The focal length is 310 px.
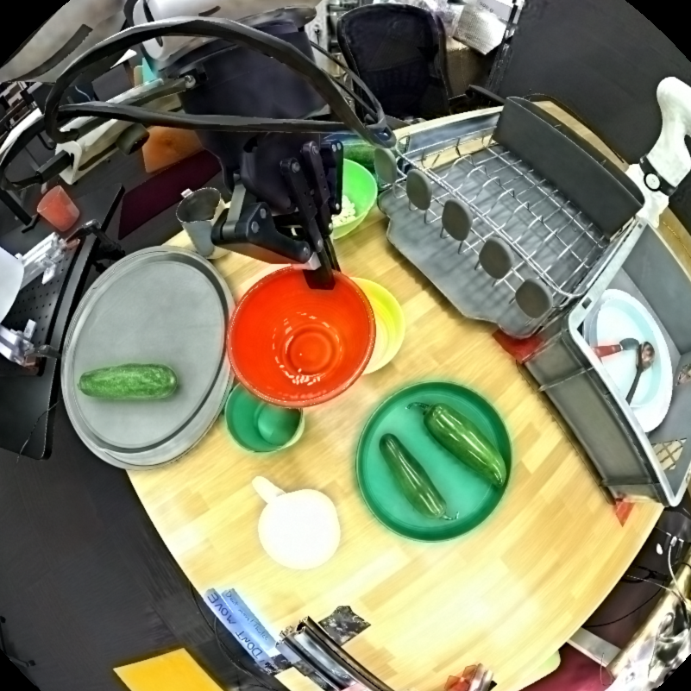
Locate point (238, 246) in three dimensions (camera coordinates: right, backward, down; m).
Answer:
(-0.054, -0.148, -0.051)

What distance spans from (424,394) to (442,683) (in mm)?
409

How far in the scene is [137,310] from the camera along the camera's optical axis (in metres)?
0.40

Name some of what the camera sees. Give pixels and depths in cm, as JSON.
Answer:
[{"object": "red cup", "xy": [58, 200], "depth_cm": 41.5}, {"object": "drying rack", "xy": [458, 210], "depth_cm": 29.7}, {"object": "red bowl", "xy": [310, 331], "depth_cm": 26.9}, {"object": "white mug", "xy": [290, 536], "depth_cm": 29.2}, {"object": "green chilli pepper", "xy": [453, 432], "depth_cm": 30.7}]

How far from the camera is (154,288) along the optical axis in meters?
0.42

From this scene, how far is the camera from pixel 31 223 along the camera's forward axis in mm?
494

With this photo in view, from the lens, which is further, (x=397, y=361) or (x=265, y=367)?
(x=397, y=361)

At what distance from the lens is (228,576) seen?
281 millimetres

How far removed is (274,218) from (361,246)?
27.3 cm

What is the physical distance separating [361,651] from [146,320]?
536mm

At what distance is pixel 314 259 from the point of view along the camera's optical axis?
0.20m

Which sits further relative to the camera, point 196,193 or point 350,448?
point 196,193

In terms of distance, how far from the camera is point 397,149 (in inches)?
13.87

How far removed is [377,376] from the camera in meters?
0.37

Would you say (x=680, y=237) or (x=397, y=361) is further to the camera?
(x=680, y=237)

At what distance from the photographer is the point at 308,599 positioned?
0.28 m

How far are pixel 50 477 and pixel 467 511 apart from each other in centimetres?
180.0

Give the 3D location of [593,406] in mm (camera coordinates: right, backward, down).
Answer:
(293, -283, 69)
